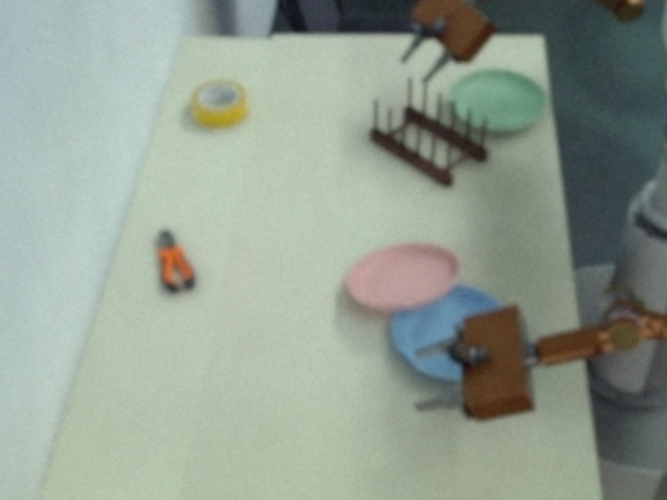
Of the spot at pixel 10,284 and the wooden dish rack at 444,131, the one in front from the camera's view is the spot at pixel 10,284.
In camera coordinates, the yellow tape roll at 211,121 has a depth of 2.01 meters.
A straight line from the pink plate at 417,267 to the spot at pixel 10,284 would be 0.70 meters long.
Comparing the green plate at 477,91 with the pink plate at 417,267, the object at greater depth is the green plate.
